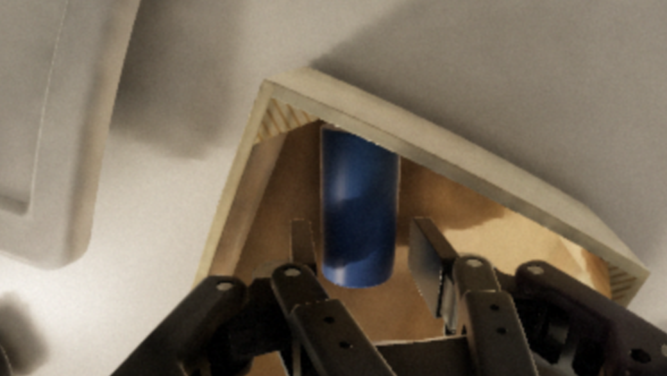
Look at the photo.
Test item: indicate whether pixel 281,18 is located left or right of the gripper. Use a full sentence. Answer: Compared with the jaws, pixel 281,18 is off to the left.
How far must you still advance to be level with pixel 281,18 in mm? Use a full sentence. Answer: Along where the gripper points, the separation between its tips and pixel 281,18 is 27 mm.
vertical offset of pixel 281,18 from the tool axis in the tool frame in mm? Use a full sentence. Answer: In the gripper's frame, pixel 281,18's up/down displacement from the approach line is 84 mm up.
